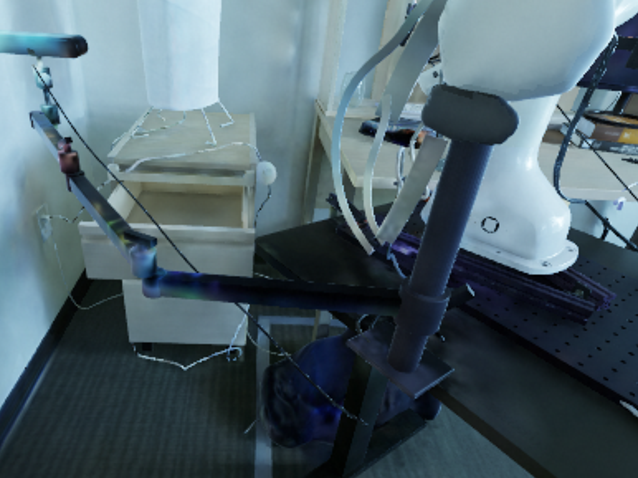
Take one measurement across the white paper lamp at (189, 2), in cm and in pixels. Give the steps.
True size ≈ 22.3 cm
Edge pixels: (137, 4), (221, 2)
Apparent size = √((221 - 137)² + (4 - 2)²) = 84 px
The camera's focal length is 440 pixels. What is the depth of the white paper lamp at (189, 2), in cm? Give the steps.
Depth = focal length × true size / apparent size = 440 × 22.3 / 84 = 116.8 cm
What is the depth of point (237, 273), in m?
1.033
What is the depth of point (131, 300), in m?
1.379
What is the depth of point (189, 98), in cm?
119.5
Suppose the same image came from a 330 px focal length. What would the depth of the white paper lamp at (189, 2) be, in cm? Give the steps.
Depth = focal length × true size / apparent size = 330 × 22.3 / 84 = 87.6 cm
